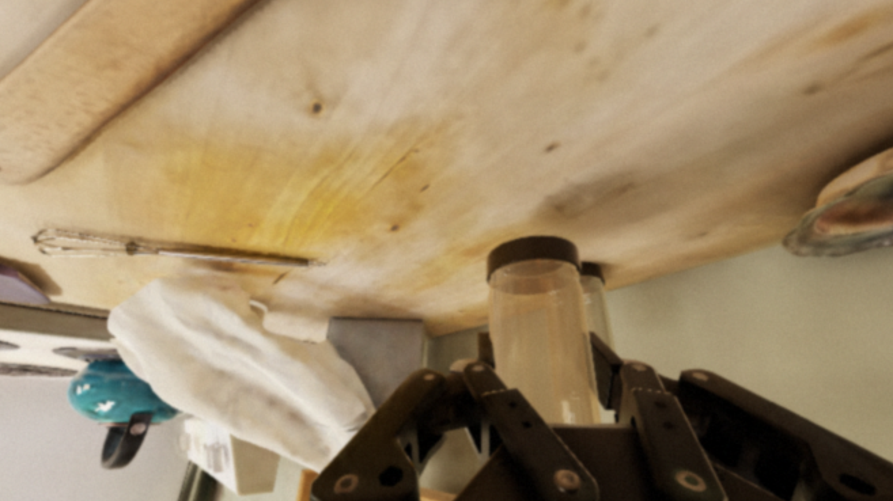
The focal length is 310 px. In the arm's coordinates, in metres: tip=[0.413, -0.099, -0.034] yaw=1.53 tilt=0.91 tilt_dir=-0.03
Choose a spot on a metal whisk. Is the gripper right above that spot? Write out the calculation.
Metal whisk: pixel (178, 253)
Spot straight below the gripper: (526, 273)
Gap right in the image ≈ -0.237 m
Gap up in the image ≈ -0.019 m, ignoring height (the point only appears above the landing spot because of the viewpoint)
Image right, in the arm's axes = (cos(yaw), sin(yaw)) = (cos(1.53), sin(1.53)) = (0.041, 0.999)
Image up, in the arm's axes = (-sin(yaw), cos(yaw)) = (-0.999, 0.041)
Move = gap right · image right + gap up · image up = -0.237 · (0.041, 0.999) + (-0.019) · (-0.999, 0.041) = (0.009, -0.238) m
Goal = tip + move = (0.413, -0.099) + (0.009, -0.238) = (0.422, -0.337) m
Length of the move = √(0.009² + (-0.238)²) = 0.238 m
Lined up (within 0.02 m)? 0.238 ≥ 0.02, so no
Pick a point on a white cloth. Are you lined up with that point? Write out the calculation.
White cloth: pixel (313, 397)
Spot straight below the gripper: (526, 273)
Gap right in the image ≈ -0.177 m
Gap up in the image ≈ -0.124 m
Image right, in the arm's axes = (cos(yaw), sin(yaw)) = (cos(1.53), sin(1.53)) = (0.041, 0.999)
Image up, in the arm's axes = (-sin(yaw), cos(yaw)) = (-0.999, 0.041)
Move = gap right · image right + gap up · image up = -0.177 · (0.041, 0.999) + (-0.124) · (-0.999, 0.041) = (0.117, -0.182) m
Goal = tip + move = (0.413, -0.099) + (0.117, -0.182) = (0.530, -0.281) m
Length of the move = √(0.117² + (-0.182)²) = 0.216 m
Lined up (within 0.02 m)? 0.216 ≥ 0.02, so no
